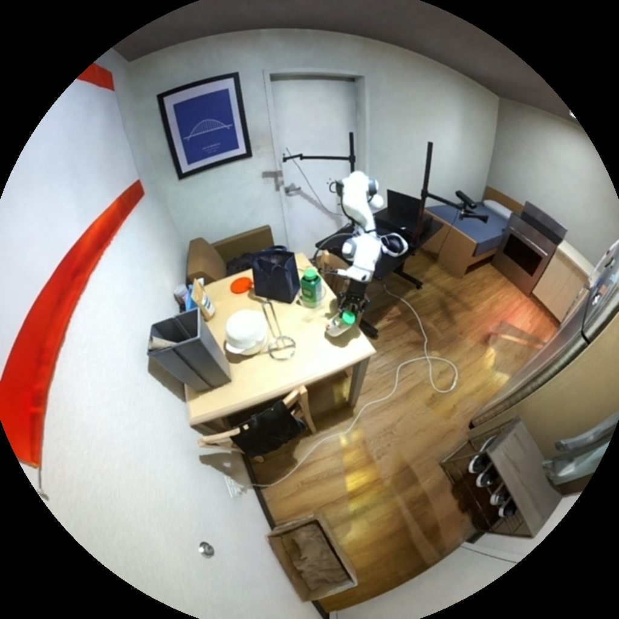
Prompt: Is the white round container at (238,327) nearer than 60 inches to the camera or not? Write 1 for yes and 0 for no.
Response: 1

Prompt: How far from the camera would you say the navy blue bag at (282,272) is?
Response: Close to 42.3 inches.

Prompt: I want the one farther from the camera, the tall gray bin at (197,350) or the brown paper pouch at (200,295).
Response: The brown paper pouch is deeper.

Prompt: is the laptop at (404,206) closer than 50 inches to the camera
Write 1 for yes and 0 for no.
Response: 0

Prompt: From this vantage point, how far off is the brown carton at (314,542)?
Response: About 31.1 inches from the camera.

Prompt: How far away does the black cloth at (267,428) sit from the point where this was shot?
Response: Around 28.0 inches.

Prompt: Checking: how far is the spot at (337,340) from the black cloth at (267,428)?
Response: 20.1 inches or so.

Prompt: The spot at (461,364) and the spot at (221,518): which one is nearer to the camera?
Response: The spot at (221,518) is nearer.

